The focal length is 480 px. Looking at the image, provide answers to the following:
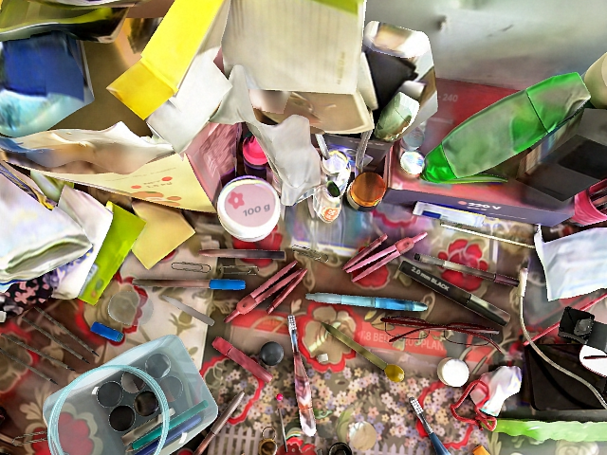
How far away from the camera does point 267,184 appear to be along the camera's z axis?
535 mm

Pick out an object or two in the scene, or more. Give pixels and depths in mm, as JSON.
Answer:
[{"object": "green translucent pouch", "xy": [534, 105], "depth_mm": 465}, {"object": "dark red eyeglasses", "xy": [469, 333], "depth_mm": 526}, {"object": "crumpled white wrapper", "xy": [510, 375], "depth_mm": 543}]

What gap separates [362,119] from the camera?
0.441 m

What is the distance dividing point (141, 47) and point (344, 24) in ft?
0.609

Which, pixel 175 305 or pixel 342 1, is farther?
pixel 175 305

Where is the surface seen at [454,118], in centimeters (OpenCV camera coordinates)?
(17.8, -12.9, 57.1)

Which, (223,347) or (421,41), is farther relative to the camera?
(223,347)

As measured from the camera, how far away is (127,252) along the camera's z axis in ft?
1.814

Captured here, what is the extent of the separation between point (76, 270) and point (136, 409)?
0.164 metres

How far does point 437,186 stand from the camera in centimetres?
55.2

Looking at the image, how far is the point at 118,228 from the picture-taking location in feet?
1.833

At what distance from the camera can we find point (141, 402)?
0.511 meters

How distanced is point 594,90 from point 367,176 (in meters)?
0.235

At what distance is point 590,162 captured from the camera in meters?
0.469

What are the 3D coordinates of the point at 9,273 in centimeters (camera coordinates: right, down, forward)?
(-26.8, 4.2, 44.2)

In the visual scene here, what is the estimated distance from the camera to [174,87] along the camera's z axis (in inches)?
13.93

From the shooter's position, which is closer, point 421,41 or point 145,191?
point 421,41

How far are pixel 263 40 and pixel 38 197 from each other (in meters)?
0.250
